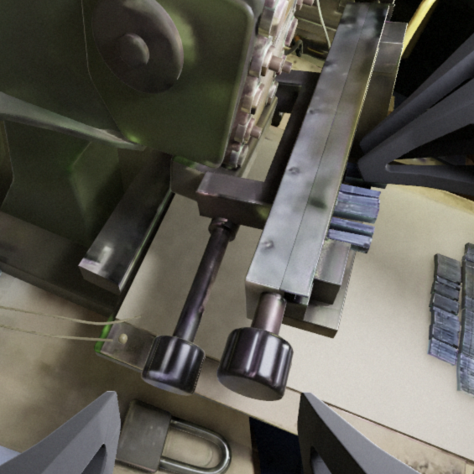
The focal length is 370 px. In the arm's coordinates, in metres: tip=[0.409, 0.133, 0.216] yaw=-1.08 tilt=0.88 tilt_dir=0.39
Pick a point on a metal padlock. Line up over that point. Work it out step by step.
Metal padlock: at (148, 440)
Going straight down, the gripper lands at: (175, 443)
Gap right in the picture ≈ -0.027 m
Gap up in the picture ≈ 0.002 m
Picture right, in the arm's axes = (cos(yaw), sin(yaw)) = (cos(-1.08), sin(-1.08)) = (0.471, -0.882)
Picture up, in the arm's axes = (-sin(yaw), cos(yaw)) = (0.882, 0.471)
Move = gap right · picture right + gap up · picture up = -0.027 · (0.471, -0.882) + 0.002 · (0.882, 0.471) = (-0.011, 0.025) m
Target = tip + move = (0.409, 0.133) + (-0.011, 0.025) = (0.398, 0.158) m
Length of the move = √((-0.011)² + 0.025²) = 0.027 m
Lined up before the move (within 0.02 m)? 0.027 ≥ 0.02, so no
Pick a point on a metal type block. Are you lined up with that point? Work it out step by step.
Metal type block: at (444, 263)
Going straight down, the gripper lands at: (175, 443)
Gap right in the picture ≈ 0.250 m
Gap up in the picture ≈ 0.163 m
Picture right, in the arm's axes = (cos(yaw), sin(yaw)) = (cos(-1.08), sin(-1.08)) = (0.471, -0.882)
Picture up, in the arm's axes = (-sin(yaw), cos(yaw)) = (0.882, 0.471)
Move = gap right · picture right + gap up · picture up = 0.250 · (0.471, -0.882) + 0.163 · (0.882, 0.471) = (0.262, -0.144) m
Target = tip + move = (0.409, 0.133) + (0.262, -0.144) = (0.671, -0.011) m
Length of the move = √(0.262² + (-0.144)²) = 0.299 m
Lined up (within 0.02 m)? 0.299 ≥ 0.02, so no
